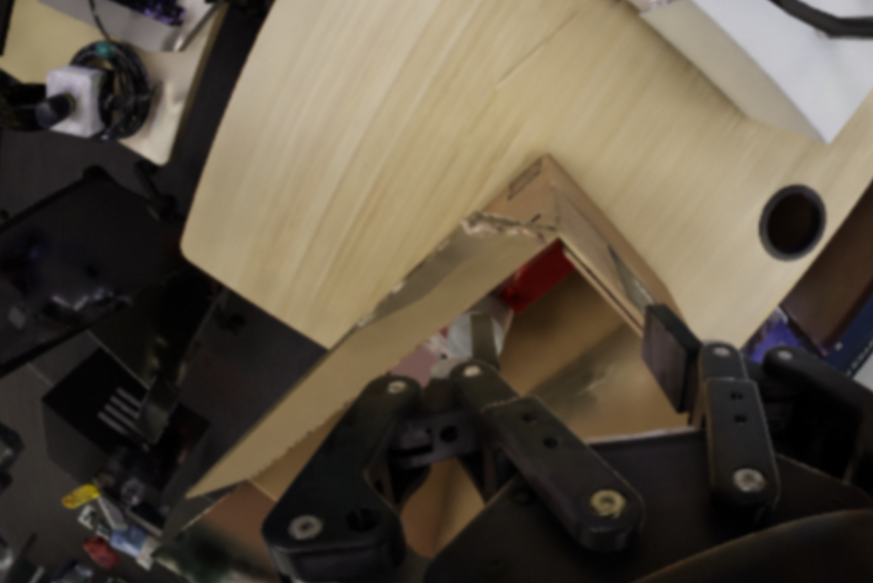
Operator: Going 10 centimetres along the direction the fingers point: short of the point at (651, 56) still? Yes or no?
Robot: Yes.
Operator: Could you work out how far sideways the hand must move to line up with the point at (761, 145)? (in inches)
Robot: 11.1 inches right.
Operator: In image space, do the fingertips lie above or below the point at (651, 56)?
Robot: Below.
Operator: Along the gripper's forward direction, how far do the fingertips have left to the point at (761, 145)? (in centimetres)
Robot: About 33.3 centimetres.
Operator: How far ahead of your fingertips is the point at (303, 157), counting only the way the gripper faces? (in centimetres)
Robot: About 39.1 centimetres.
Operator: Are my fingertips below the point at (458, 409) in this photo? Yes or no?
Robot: No.
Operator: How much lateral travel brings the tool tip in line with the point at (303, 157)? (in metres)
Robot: 0.216 metres left.
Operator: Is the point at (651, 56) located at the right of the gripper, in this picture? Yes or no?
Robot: Yes.
